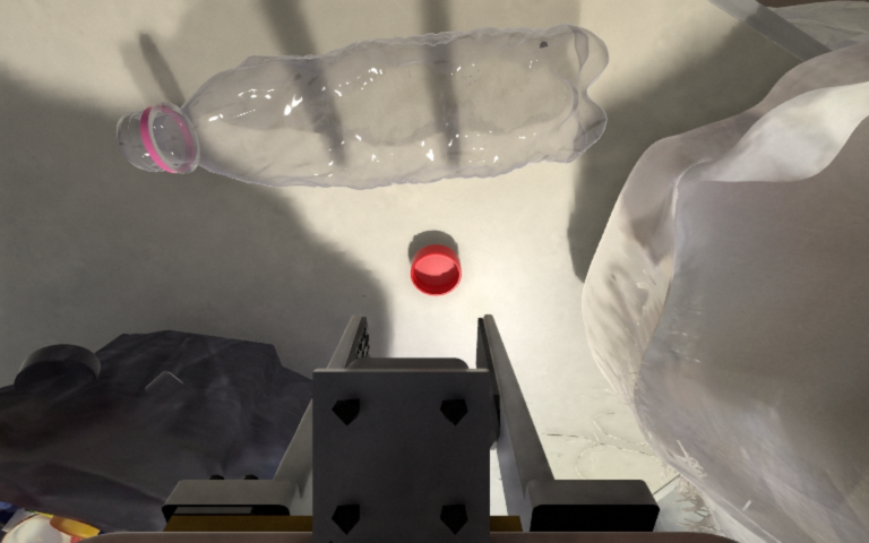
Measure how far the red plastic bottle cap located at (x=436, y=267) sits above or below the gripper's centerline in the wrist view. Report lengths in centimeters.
up by 0.3 cm
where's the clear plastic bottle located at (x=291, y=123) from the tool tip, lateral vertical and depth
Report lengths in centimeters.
left by 5.0 cm, up by 8.9 cm and forward by 1.4 cm
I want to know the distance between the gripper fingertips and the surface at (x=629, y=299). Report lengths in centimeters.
10.0 cm
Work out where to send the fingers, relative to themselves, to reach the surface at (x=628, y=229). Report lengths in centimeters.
right by 10.1 cm, up by 3.9 cm and forward by 3.9 cm
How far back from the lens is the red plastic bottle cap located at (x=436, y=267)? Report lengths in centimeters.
24.3 cm
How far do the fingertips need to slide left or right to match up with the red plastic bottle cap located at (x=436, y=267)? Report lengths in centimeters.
right by 0.6 cm
